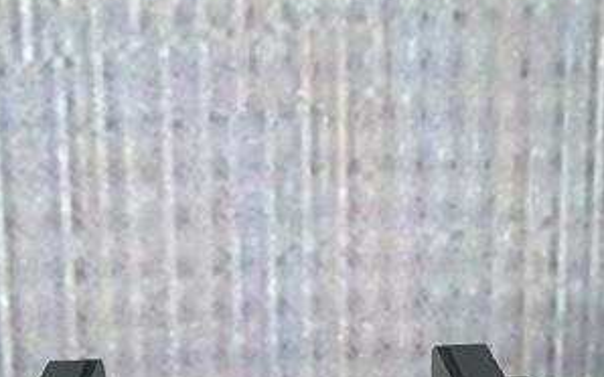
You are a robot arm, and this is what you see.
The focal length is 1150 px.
* **the spot at pixel (380, 201) camera range:** 27.7 centimetres
* **depth reading for the spot at pixel (23, 59):** 26.5 centimetres
* **the spot at pixel (590, 323) depth:** 28.6 centimetres
